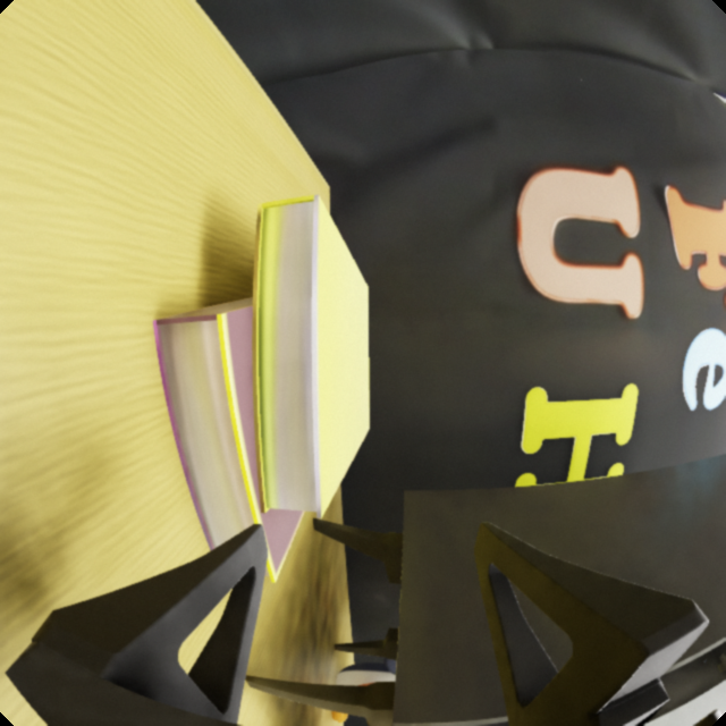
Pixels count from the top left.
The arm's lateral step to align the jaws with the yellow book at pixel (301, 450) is 3.5 cm left.
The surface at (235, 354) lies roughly 10.3 cm from the fingertips.
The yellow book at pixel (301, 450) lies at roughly 17.3 cm from the camera.
